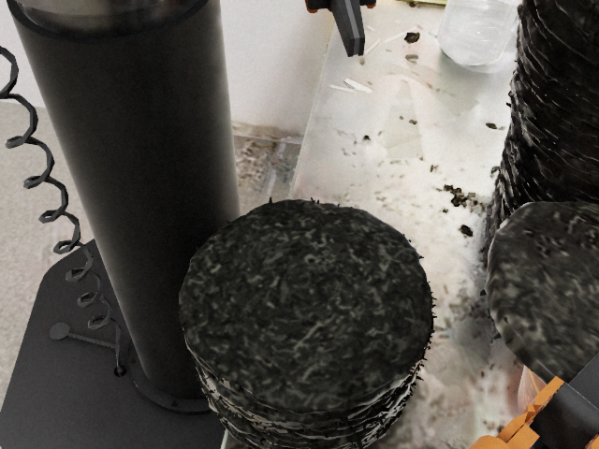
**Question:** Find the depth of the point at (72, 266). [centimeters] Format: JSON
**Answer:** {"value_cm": 107.4}

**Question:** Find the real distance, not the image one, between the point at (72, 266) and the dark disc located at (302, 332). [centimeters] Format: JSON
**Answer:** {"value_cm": 62.3}

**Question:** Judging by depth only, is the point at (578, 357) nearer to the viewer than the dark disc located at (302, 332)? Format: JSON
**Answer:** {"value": true}

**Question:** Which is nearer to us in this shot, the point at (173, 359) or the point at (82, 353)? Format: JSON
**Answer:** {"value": "point at (173, 359)"}

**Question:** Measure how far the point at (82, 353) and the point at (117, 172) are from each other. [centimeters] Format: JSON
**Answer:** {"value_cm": 48.3}

